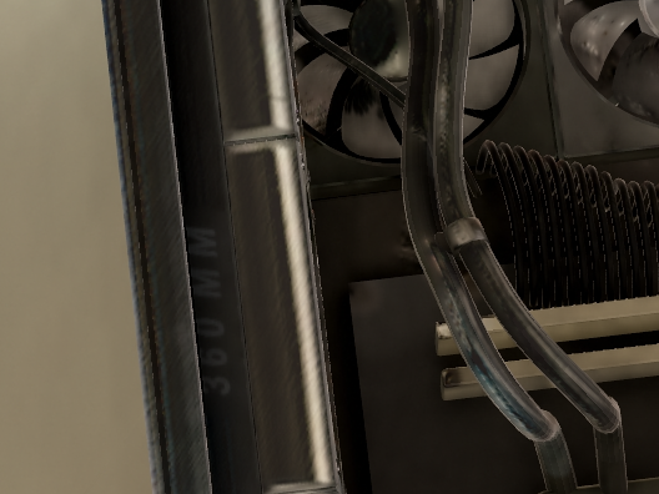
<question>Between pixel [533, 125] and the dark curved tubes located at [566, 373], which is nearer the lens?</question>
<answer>the dark curved tubes located at [566, 373]</answer>
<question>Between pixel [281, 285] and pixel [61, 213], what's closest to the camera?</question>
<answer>pixel [281, 285]</answer>
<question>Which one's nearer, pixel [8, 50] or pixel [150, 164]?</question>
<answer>pixel [150, 164]</answer>
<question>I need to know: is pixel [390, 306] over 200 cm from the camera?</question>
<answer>no</answer>
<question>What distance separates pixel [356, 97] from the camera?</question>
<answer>112.4 cm</answer>
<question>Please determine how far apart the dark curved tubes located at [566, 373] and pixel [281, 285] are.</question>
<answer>10.0 cm</answer>
